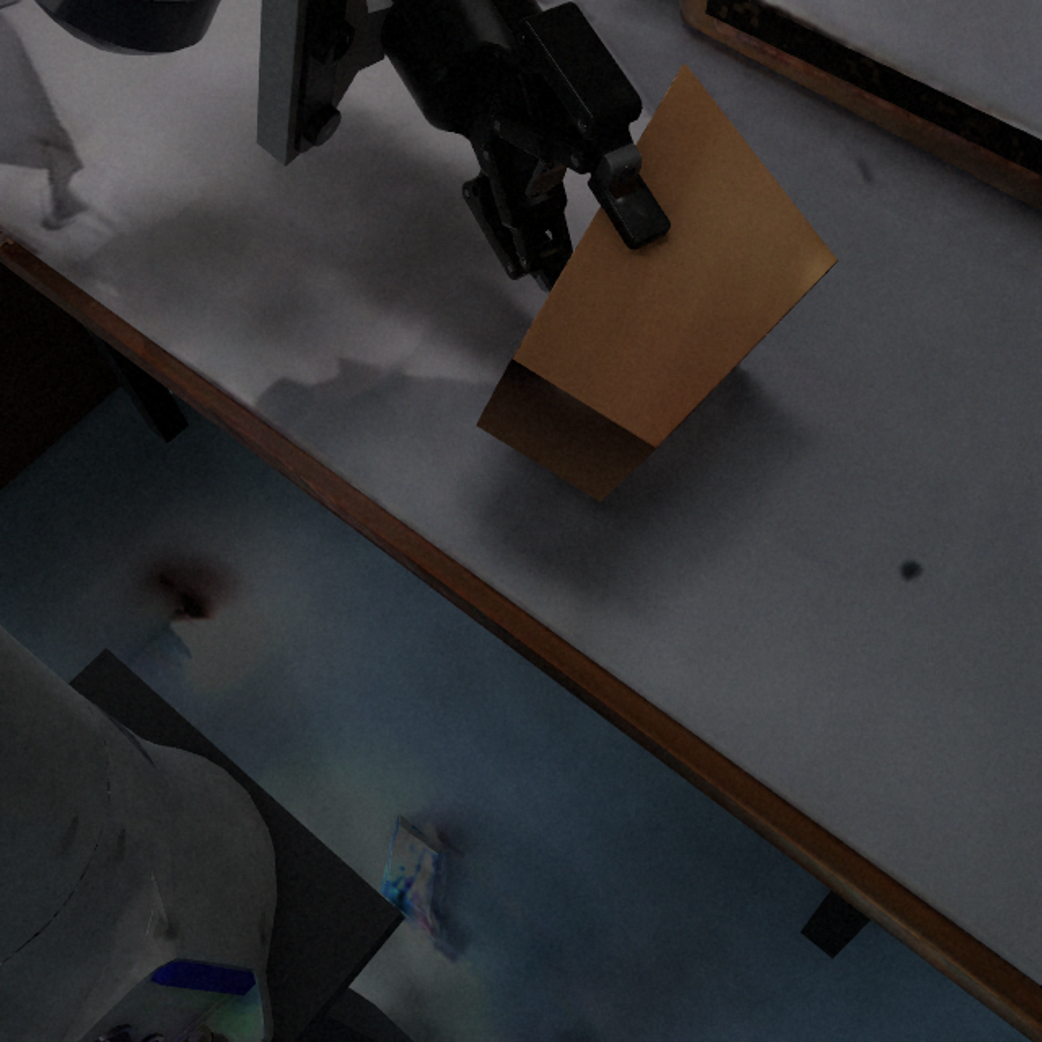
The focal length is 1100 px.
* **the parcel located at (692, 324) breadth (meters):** 0.089
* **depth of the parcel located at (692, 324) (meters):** 0.476
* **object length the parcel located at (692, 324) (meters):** 0.171
